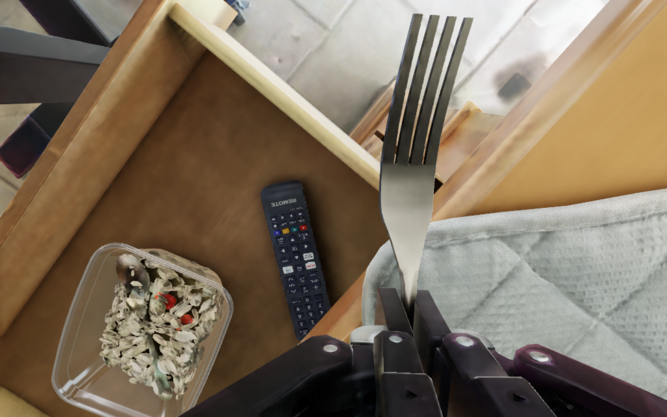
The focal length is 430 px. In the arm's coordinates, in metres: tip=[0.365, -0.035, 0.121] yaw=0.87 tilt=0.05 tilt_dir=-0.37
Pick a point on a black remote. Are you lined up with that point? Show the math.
Black remote: pixel (290, 225)
Where the gripper would land: (391, 283)
Gap right in the image ≈ -0.062 m
Gap up in the image ≈ -0.052 m (measured in the arm's xy plane; from this camera angle, the point appears above the landing spot)
Image right, in the arm's axes = (cos(yaw), sin(yaw)) = (cos(0.87), sin(0.87)) = (0.645, 0.764)
Image up, in the arm's axes = (-sin(yaw), cos(yaw)) = (-0.764, 0.645)
Move = gap right * image right + gap up * image up = -0.062 * (0.645, 0.764) + (-0.052) * (-0.764, 0.645) = (0.000, -0.081) m
Goal = tip + move = (0.365, -0.035) + (0.000, -0.081) = (0.365, -0.116) m
Length of the move = sqrt(0.000^2 + (-0.081)^2) = 0.081 m
Lined up (within 0.02 m)? 0.081 >= 0.02, so no
